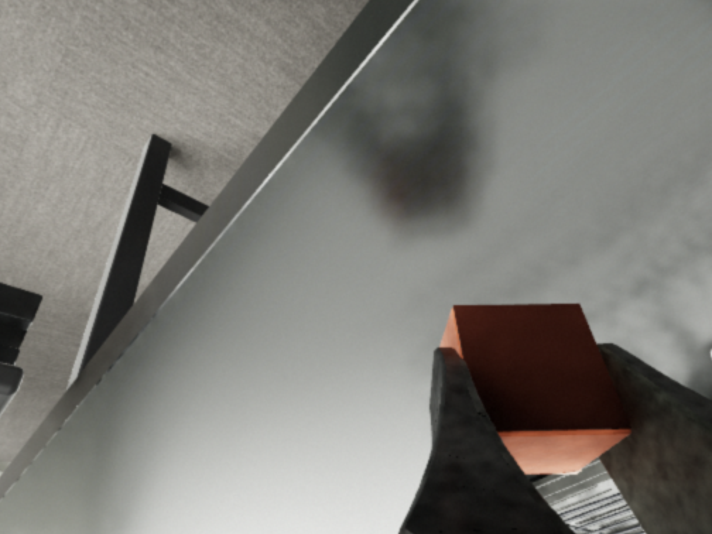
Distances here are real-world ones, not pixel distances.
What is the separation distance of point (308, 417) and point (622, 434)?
0.514 ft

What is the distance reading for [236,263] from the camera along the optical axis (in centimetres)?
14.2

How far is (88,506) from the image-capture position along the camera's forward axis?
264 mm

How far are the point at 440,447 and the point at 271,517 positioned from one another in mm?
311

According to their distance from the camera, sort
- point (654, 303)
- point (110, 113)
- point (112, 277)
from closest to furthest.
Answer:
1. point (654, 303)
2. point (112, 277)
3. point (110, 113)

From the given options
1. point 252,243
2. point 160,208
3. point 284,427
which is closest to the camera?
point 252,243

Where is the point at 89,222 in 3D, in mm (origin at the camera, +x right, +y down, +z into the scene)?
(-588, -98, 986)

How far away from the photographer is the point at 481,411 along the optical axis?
0.283 ft

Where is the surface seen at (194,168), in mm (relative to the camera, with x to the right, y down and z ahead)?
(-337, -205, 931)

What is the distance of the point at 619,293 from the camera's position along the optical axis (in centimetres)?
18.8

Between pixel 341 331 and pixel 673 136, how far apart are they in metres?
0.13

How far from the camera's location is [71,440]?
8.07 inches

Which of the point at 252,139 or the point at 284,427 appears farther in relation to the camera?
the point at 252,139

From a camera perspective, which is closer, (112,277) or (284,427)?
(284,427)

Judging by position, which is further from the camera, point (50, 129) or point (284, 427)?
point (50, 129)

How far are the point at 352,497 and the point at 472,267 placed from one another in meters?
0.24

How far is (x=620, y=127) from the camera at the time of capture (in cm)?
12.7

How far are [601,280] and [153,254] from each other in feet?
3.53

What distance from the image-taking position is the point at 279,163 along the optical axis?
119 mm

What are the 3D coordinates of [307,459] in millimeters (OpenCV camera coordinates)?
(-29, 114, 264)

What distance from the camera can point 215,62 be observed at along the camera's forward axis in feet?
2.58

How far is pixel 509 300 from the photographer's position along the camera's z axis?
179 mm

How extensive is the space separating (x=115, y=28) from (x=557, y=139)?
2.717 feet
